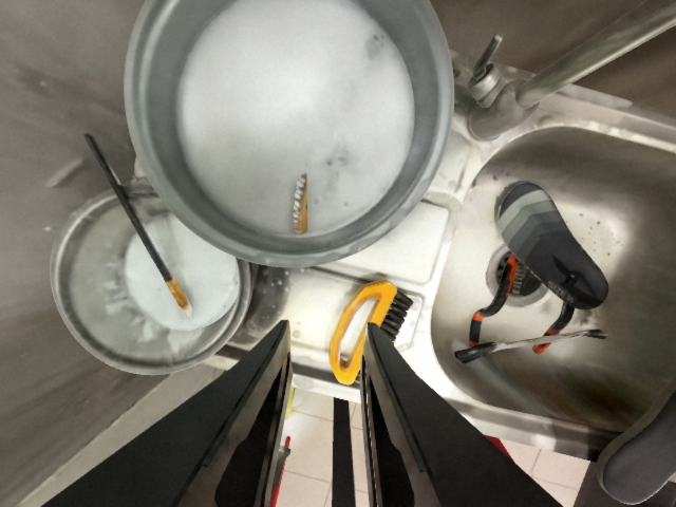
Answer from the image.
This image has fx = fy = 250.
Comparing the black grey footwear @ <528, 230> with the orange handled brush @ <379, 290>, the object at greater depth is the black grey footwear.
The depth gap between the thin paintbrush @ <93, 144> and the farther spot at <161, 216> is 67 mm.
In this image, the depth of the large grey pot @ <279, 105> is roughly 196 mm.
